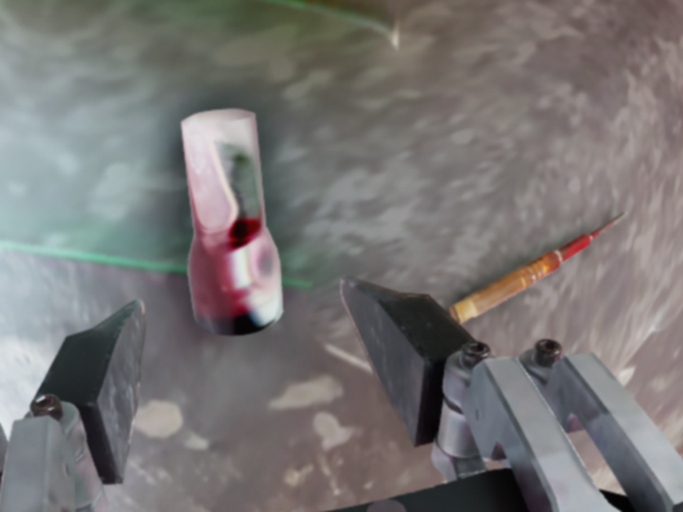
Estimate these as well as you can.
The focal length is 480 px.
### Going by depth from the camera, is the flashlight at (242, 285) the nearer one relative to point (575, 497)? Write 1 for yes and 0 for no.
0

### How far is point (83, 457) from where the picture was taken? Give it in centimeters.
6.4 cm from the camera.

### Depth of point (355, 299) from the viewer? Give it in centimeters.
Looks like 12.6 cm.

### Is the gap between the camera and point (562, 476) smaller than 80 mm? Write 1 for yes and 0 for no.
1

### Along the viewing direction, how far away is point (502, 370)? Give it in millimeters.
66 mm or so.

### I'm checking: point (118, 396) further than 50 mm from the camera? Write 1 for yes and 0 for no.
1

